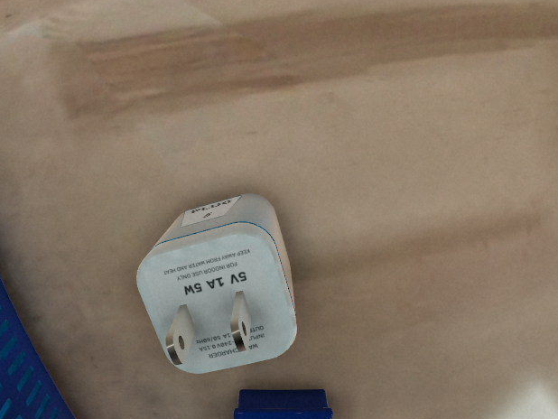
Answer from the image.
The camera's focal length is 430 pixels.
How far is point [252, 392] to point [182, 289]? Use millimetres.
71 millimetres or so.
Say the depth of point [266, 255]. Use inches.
The camera is 3.5 inches from point [266, 255].
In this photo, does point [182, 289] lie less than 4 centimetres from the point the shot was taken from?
no
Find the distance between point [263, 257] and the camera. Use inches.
Depth: 3.5 inches.
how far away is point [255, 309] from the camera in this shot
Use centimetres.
It's about 9.0 centimetres away.
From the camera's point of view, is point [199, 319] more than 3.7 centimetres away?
yes
